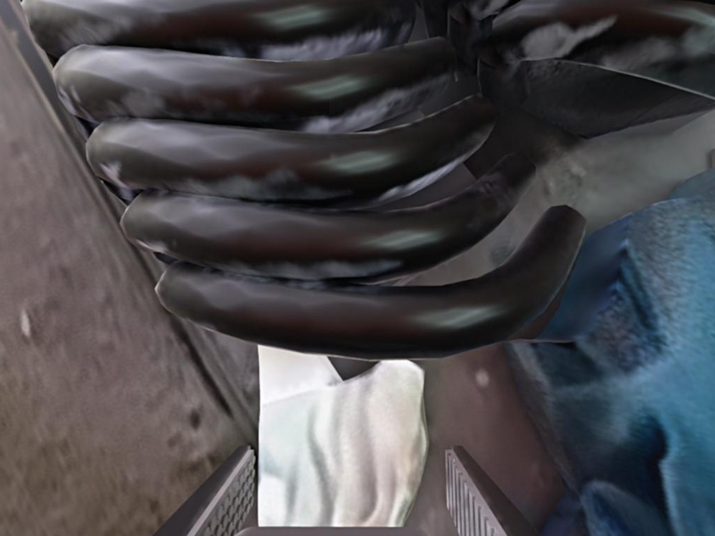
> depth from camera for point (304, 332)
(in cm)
roughly 7.2 cm
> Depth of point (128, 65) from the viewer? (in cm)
roughly 8.0 cm
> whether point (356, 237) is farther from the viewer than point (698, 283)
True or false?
false
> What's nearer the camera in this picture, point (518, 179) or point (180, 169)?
point (180, 169)
